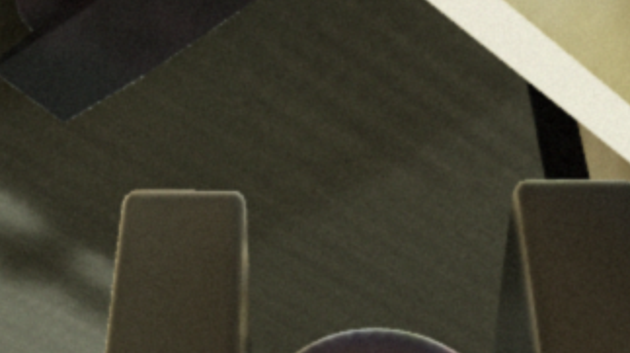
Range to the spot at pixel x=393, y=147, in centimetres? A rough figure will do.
124 cm.

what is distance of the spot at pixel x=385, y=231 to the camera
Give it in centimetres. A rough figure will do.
132 cm.

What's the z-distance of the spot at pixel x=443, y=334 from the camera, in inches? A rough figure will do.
57 in.

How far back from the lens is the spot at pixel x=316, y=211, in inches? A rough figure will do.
51 in.

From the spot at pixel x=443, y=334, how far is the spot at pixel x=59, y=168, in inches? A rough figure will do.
17 in.

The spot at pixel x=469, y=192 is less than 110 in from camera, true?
Yes.

